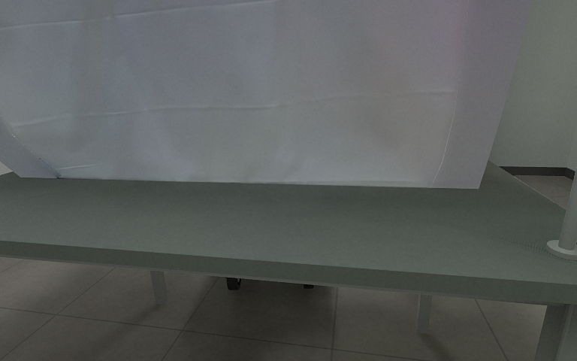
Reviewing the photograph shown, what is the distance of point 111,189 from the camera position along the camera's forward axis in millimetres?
705

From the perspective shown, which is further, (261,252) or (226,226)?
(226,226)

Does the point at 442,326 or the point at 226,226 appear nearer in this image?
the point at 226,226

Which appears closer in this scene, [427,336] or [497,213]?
[497,213]

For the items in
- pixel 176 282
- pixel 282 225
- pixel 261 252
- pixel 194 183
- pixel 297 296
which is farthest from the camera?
pixel 176 282

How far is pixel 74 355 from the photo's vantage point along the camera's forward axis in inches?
48.07

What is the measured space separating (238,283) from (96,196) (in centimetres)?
101.2

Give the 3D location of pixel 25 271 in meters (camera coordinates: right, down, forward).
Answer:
(-1.428, 0.492, 1.788)

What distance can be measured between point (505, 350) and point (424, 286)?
1.120 meters

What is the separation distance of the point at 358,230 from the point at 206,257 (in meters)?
0.218

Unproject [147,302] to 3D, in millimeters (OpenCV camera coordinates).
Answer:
(-642, 556, 1499)

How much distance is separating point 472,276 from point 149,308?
4.730 ft

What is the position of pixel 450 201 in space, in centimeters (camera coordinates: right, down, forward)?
(28.5, 3.8, 57.8)

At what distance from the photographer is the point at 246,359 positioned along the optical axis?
1.176 meters

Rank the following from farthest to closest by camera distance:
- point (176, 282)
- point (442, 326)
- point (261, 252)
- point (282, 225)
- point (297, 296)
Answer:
point (176, 282) → point (297, 296) → point (442, 326) → point (282, 225) → point (261, 252)

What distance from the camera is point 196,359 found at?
1.183 m

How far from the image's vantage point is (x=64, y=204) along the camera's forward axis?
2.068 feet

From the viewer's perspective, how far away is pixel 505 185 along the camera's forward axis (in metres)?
0.652

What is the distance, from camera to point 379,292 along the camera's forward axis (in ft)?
4.980

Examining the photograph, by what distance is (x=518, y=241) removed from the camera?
0.437 metres

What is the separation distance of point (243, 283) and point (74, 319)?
73.5 centimetres

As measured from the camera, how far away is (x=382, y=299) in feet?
4.812

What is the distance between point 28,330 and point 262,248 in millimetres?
1476
